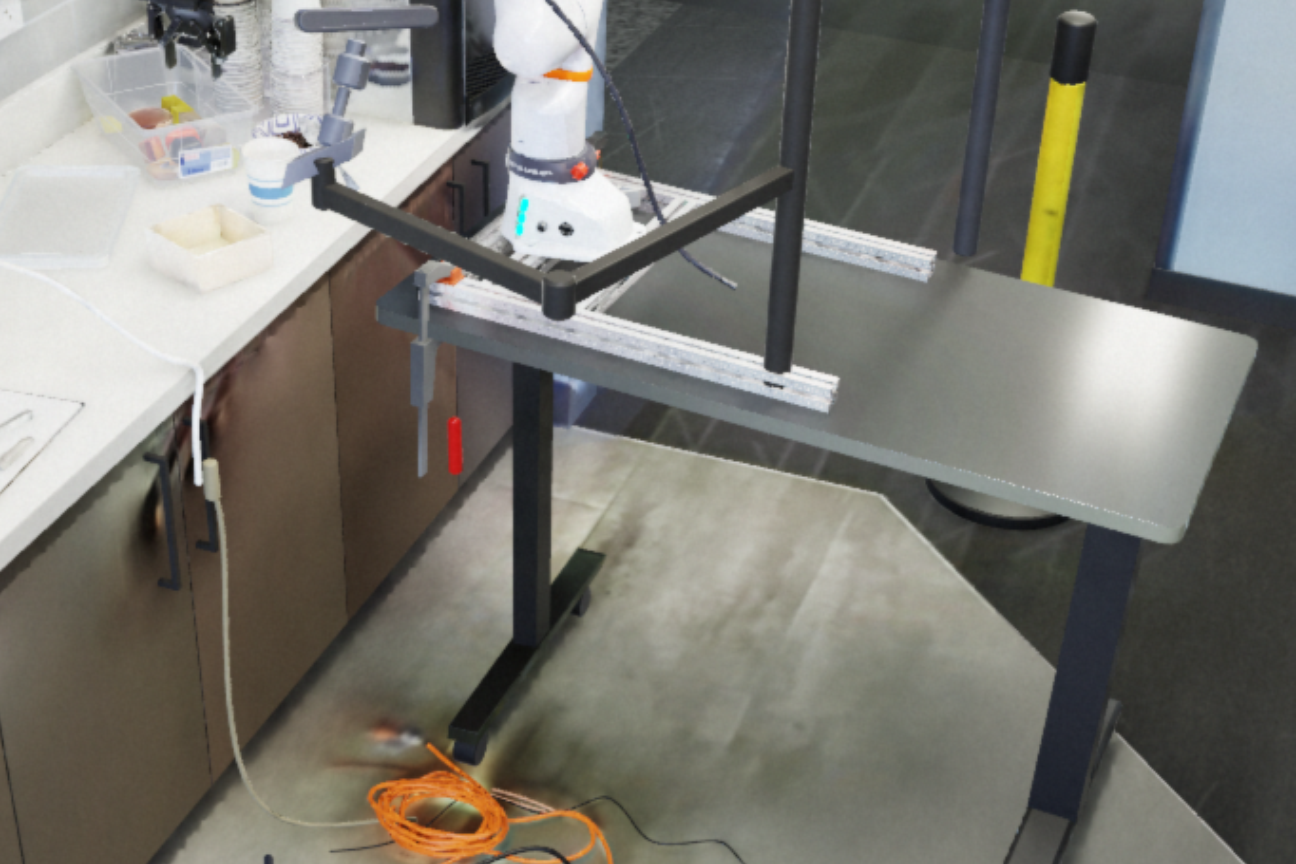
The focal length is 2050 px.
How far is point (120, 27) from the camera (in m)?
3.57
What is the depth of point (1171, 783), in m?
3.49
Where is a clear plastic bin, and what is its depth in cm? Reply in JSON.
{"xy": [225, 116], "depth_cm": 326.3}
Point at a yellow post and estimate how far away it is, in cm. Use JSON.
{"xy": [1059, 156], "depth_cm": 382.0}
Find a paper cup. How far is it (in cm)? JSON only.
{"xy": [272, 209], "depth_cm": 318.2}
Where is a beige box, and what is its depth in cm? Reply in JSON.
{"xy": [190, 238], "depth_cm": 310.1}
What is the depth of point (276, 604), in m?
3.29
